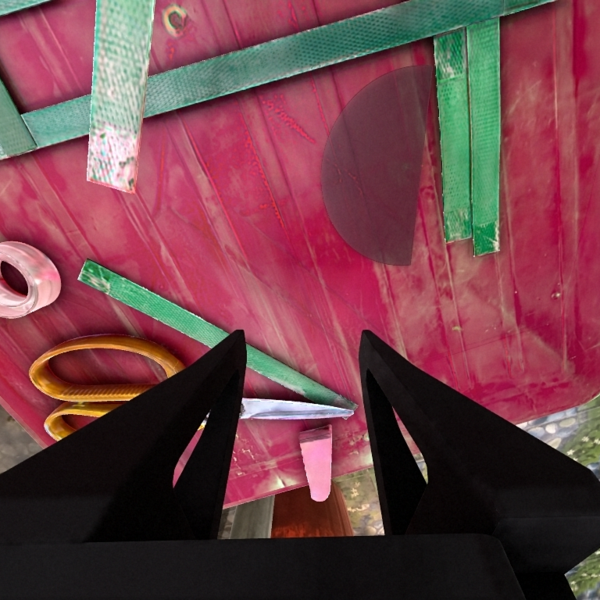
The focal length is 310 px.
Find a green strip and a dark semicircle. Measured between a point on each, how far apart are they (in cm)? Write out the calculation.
Green strip: at (116, 127), depth ≈ 9.6 cm
Dark semicircle: at (372, 187), depth ≈ 16.8 cm
Offset in the image plane ≈ 9.4 cm
Depth offset = 16.8 − 9.6 = 7.2 cm
Straight-line distance = √(offset in the image plane² + depth offset²) = √(9.4² + 7.2²) = 11.8 cm
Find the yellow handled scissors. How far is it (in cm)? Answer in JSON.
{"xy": [39, 372], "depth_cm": 19.3}
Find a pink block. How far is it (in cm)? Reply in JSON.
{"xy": [312, 458], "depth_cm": 23.3}
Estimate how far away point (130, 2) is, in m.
0.086
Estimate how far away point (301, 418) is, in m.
0.219
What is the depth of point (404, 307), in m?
0.199
